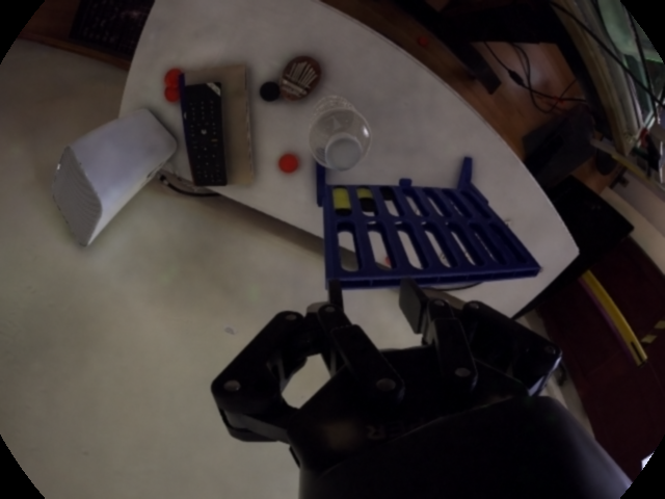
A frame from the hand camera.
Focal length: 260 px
distance from the white router at x=112, y=173 to point x=383, y=188?
A. 15 in B. 7 in C. 10 in D. 22 in
Answer: A.
The blue rack at x=508, y=255 to the black remote at x=212, y=153, how far?
A. 31 in B. 16 in
Answer: B.
The white router at x=112, y=173 and point x=417, y=376: which one is nearer to the camera?
A. point x=417, y=376 B. the white router at x=112, y=173
Answer: A.
Depth of the blue rack at x=508, y=255 from the viewer?
A. 10 in B. 16 in C. 7 in
Answer: A.
